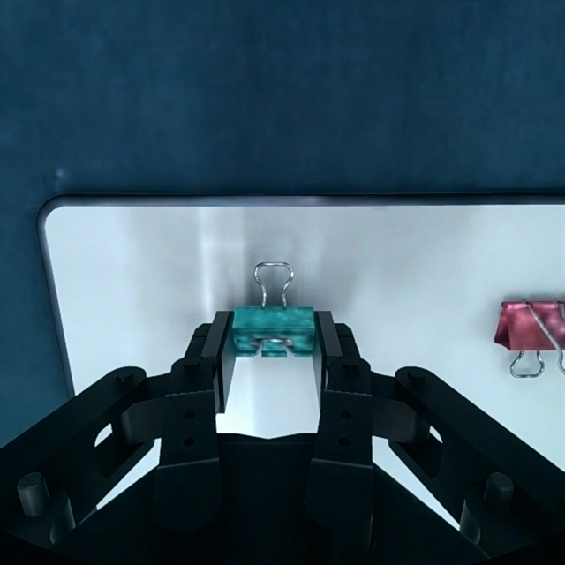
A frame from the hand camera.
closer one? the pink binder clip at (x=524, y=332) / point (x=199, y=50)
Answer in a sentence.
In the depth comparison of the pink binder clip at (x=524, y=332) and point (x=199, y=50), the closer one is point (x=199, y=50).

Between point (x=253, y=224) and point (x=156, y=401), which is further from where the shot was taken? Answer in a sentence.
Comparing how far point (x=156, y=401) and point (x=253, y=224) are from the camera, the farther is point (x=253, y=224).

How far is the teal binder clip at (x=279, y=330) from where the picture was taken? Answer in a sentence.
The image puts the teal binder clip at (x=279, y=330) at a depth of 16.7 cm.

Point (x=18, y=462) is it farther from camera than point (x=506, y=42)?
No

